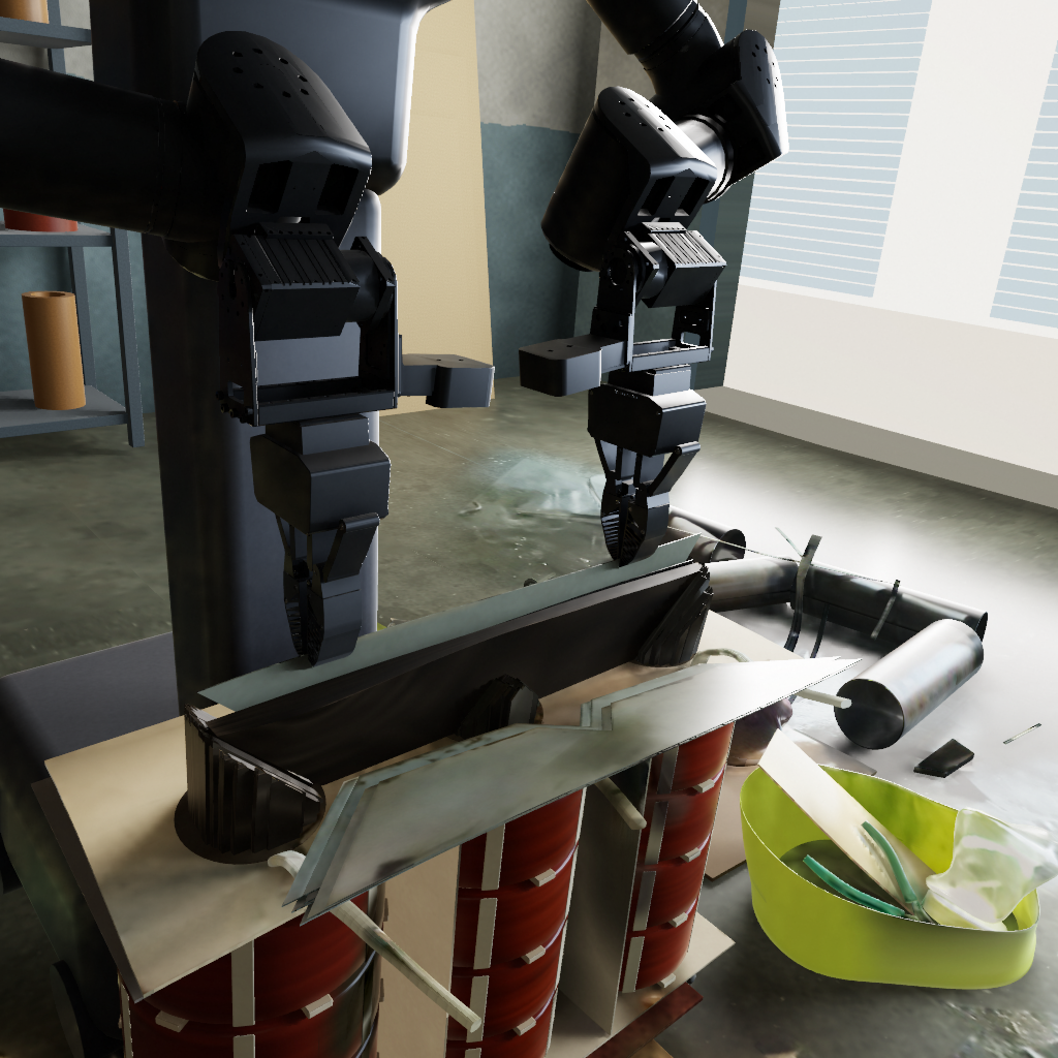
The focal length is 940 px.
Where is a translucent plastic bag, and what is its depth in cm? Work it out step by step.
Location: (995, 889)
Edges: (972, 916), (1017, 824)
Size in pixels = √((1017 - 972)² + (916 - 824)²) = 102 px
Physical size ≈ 11.9 cm
Distance = focal length × physical size / size in pixels = 940 × 11.9 / 102 = 109.7 cm
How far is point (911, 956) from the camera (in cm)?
106.2
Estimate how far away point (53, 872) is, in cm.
86.6
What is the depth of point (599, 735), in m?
0.642
